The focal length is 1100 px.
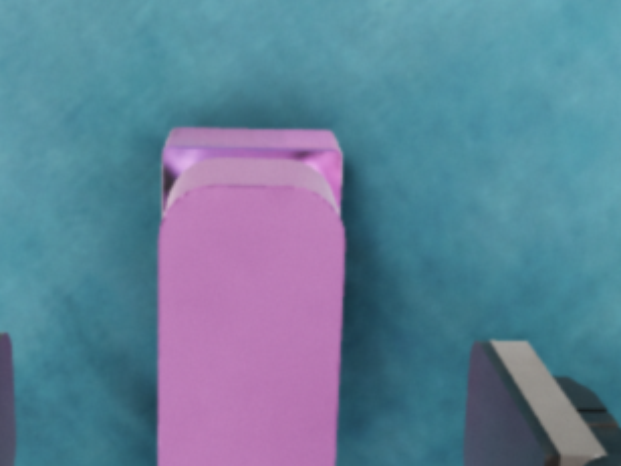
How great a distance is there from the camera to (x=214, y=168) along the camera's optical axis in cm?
17.3

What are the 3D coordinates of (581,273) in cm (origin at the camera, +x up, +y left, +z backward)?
(-0.7, -5.0, -21.0)

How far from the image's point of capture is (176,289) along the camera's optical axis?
0.543 feet

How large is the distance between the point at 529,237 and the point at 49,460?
10.2 cm

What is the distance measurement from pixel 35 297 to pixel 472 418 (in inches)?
3.59

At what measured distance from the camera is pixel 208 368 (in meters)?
0.169

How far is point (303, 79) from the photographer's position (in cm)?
19.7

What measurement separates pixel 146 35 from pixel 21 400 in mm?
75

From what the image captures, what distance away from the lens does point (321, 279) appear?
0.166 meters

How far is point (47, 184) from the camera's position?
200 millimetres

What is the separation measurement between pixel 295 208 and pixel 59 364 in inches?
2.79

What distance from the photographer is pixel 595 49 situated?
19.9 cm

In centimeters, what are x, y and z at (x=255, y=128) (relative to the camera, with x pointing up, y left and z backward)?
(1.9, 1.0, -19.9)

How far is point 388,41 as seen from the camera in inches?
7.73

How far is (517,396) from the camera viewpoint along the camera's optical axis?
13.3cm

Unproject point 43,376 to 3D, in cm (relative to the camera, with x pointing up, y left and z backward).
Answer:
(-2.8, 5.2, -20.9)

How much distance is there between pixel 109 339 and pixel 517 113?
8.6 cm

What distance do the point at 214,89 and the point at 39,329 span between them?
57 mm
